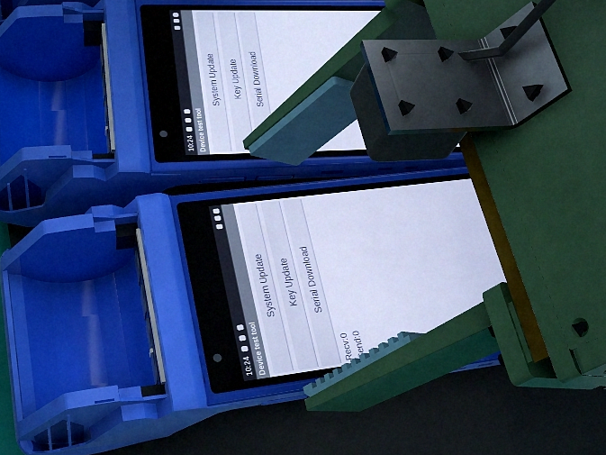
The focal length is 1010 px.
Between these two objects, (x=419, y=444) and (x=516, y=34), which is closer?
(x=516, y=34)

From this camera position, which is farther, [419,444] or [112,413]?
[419,444]

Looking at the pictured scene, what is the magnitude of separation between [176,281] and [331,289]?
57mm

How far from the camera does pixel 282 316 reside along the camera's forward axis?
35.8cm

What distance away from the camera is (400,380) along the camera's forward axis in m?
0.30

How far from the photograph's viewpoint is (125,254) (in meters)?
0.38

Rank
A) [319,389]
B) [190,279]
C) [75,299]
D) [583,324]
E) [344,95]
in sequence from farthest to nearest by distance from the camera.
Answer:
[75,299] > [190,279] > [344,95] > [319,389] > [583,324]

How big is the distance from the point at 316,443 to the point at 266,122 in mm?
124

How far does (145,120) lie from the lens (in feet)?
1.26

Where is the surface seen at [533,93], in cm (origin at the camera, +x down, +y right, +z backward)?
(-3.3, 5.7, -24.8)

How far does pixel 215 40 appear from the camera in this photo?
1.339 ft

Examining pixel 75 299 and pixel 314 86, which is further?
pixel 75 299

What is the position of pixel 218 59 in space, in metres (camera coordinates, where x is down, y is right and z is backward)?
(-0.067, -0.034, -0.404)

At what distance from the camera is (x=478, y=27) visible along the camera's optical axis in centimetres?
26.9

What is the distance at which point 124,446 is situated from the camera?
37.9cm

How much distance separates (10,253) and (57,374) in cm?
4.8

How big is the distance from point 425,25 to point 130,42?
13.6cm

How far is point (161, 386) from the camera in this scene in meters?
0.34

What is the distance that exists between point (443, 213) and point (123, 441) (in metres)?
0.15

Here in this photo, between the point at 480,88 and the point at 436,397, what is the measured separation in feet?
0.54

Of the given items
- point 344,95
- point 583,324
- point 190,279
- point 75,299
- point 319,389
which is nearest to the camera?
point 583,324

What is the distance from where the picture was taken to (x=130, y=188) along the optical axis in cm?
38.7

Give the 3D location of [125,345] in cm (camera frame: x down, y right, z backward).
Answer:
(4.5, -6.7, -38.0)
